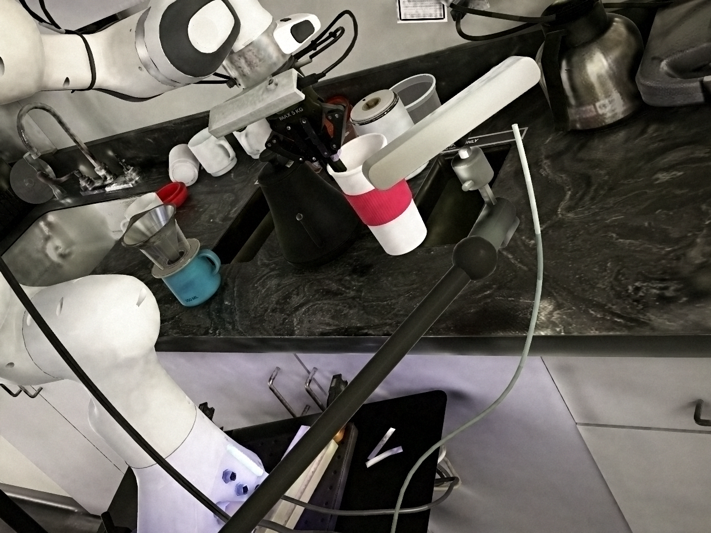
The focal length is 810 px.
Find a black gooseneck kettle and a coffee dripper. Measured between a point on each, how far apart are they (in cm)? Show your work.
Black gooseneck kettle: at (309, 200), depth: about 128.7 cm
Coffee dripper: at (184, 252), depth: about 138.2 cm
Difference in the image plane: about 23.4 cm
Depth difference = 138.2 - 128.7 = 9.5 cm
Straight-line distance = sqrt(difference in the image plane^2 + depth difference^2) = sqrt(23.4^2 + 9.5^2) = 25.3 cm
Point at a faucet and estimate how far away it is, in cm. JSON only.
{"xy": [93, 159], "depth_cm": 209.2}
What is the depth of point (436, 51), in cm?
150.7
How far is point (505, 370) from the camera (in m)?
1.08
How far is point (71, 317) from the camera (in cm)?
86.1
